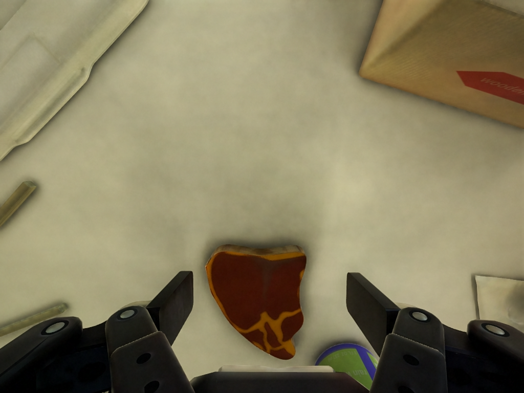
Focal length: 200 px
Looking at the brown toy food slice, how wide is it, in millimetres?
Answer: 57 mm
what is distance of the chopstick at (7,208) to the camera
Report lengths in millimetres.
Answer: 127 mm
